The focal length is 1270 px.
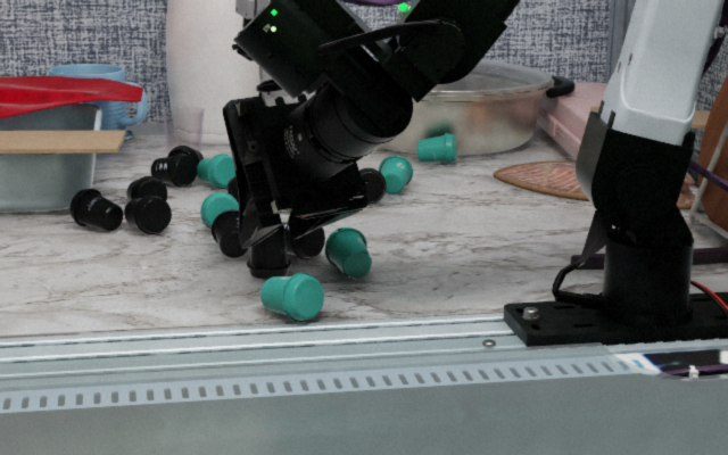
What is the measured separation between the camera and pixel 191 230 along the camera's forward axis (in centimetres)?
117.5

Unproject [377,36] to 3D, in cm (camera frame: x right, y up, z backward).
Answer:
(0.9, 12.6, -83.9)

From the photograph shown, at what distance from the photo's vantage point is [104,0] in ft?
5.293

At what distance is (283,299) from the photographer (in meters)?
0.926

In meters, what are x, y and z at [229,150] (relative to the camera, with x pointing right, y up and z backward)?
(-0.160, 0.091, -1.513)

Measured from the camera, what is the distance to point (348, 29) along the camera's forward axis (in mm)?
859

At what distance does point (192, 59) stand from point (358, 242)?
1.787ft

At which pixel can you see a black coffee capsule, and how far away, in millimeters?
(158,165), 1333 millimeters

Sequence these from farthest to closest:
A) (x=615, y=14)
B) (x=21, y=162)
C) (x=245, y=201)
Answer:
(x=615, y=14) > (x=21, y=162) > (x=245, y=201)

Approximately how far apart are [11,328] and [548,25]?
3.368ft

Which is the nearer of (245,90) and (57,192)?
(57,192)

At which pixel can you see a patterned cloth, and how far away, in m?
[551, 182], 1.355 m

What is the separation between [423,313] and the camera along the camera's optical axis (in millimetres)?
964

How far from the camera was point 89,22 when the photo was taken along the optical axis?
1.617 meters

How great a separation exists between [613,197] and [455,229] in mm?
324

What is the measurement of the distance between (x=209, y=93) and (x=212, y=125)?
39 millimetres

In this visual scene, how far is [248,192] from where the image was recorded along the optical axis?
0.999m

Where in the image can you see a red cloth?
[36, 88]

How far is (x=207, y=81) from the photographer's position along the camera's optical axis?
1508 millimetres

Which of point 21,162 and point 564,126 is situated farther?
point 564,126
